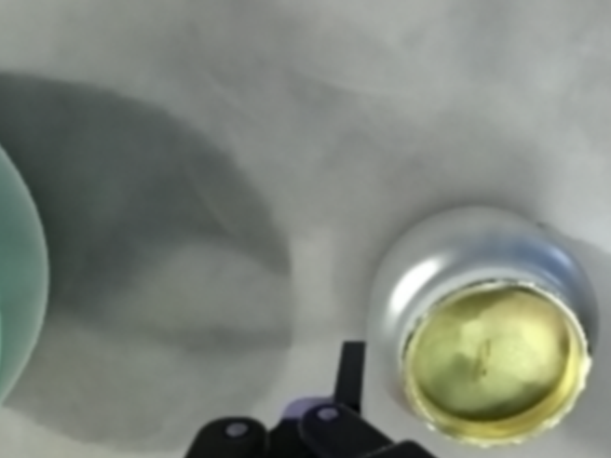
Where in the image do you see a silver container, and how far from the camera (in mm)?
(480, 316), 168 mm

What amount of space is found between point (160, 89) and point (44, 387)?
0.143m

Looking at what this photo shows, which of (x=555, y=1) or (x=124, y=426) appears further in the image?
(x=124, y=426)

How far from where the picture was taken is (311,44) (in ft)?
0.678

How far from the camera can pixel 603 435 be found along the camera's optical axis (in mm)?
218

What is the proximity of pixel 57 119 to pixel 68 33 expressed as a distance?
0.099 ft

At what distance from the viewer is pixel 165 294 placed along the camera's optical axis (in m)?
0.235

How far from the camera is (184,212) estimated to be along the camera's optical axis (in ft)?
0.743

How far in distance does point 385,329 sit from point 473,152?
0.252 feet

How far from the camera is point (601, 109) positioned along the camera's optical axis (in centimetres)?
19.5

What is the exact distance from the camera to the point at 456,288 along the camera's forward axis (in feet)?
0.507

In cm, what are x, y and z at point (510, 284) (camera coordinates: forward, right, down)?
(15.1, 6.1, 1.6)

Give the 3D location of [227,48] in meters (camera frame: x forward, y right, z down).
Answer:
(0.212, -0.024, -0.060)

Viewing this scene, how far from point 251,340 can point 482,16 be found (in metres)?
0.152

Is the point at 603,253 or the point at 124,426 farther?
the point at 124,426

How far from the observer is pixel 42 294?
19.2 cm

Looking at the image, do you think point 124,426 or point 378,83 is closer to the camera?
point 378,83

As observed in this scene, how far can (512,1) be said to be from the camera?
193mm
